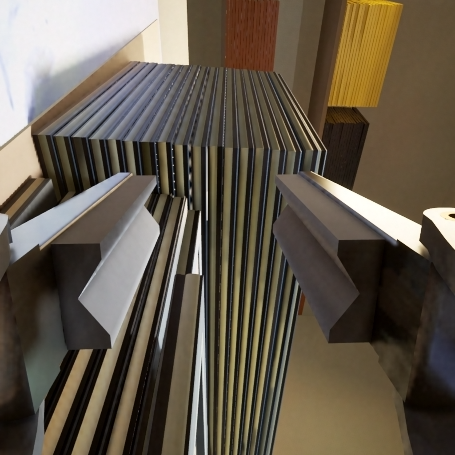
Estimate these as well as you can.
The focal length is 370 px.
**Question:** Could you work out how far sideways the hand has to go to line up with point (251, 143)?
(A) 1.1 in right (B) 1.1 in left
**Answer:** (A) 1.1 in right

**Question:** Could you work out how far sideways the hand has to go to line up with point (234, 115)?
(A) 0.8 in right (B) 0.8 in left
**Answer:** (A) 0.8 in right

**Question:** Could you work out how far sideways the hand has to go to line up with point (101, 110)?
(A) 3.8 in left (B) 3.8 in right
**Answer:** (A) 3.8 in left

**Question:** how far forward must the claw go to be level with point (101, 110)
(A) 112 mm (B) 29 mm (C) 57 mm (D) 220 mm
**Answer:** (D) 220 mm

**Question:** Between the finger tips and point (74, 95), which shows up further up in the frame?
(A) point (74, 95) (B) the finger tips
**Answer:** (A) point (74, 95)

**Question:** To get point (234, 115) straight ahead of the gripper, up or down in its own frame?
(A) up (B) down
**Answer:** (A) up

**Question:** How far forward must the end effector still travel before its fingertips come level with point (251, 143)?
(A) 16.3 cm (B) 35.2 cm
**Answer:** (A) 16.3 cm

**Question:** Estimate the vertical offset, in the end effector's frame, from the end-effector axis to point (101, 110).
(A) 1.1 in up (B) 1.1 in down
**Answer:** (A) 1.1 in up

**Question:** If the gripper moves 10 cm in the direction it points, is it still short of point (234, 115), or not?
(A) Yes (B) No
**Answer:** (A) Yes

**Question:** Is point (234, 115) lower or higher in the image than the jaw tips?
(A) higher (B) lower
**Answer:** (A) higher

